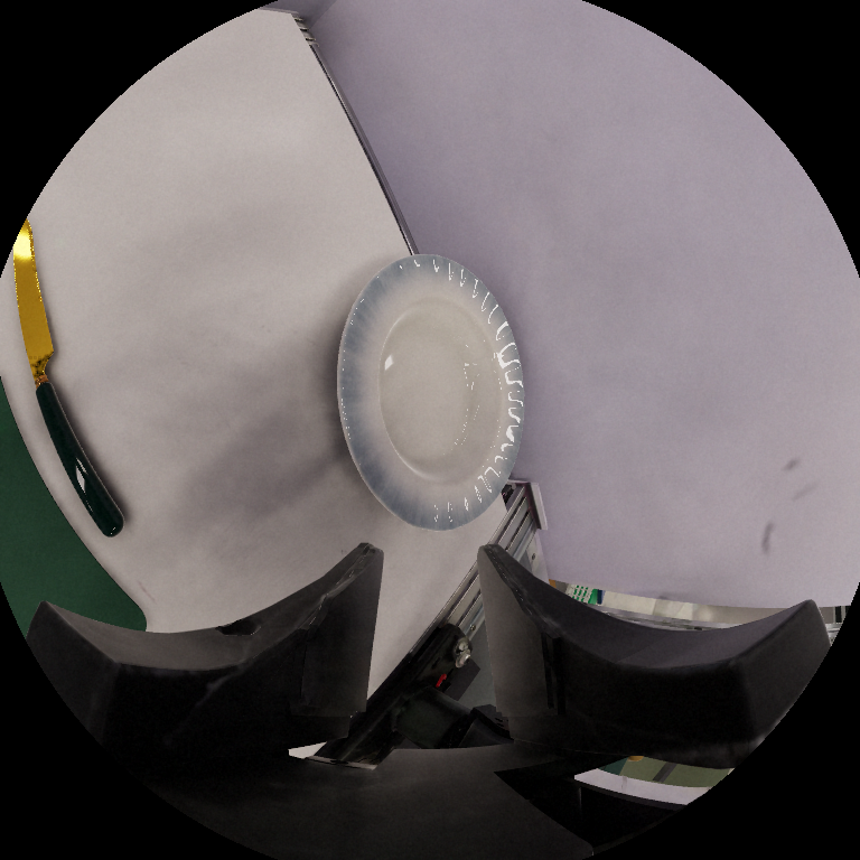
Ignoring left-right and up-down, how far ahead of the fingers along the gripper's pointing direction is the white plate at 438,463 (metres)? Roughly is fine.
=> 0.12 meters
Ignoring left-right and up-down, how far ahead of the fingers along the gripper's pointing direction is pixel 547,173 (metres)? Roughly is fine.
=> 0.23 meters
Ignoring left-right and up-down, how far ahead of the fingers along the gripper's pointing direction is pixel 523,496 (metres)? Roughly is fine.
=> 0.21 meters
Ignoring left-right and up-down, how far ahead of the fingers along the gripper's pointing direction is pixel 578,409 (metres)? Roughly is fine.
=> 0.19 meters
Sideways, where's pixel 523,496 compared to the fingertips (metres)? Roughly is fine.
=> 0.13 meters to the right
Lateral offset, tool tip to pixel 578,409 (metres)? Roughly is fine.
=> 0.16 meters to the right
